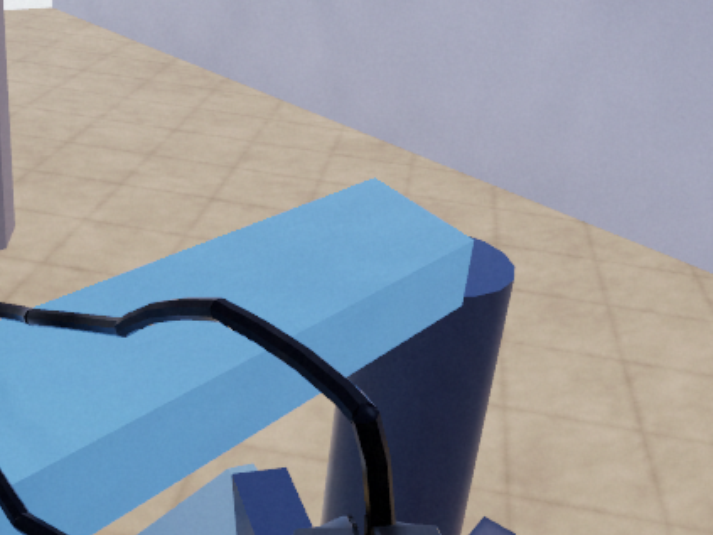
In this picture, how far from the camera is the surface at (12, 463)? 30.0 centimetres or so.
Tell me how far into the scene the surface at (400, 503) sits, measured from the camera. Around 60.0 centimetres.
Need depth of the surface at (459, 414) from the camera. 57.8 centimetres.
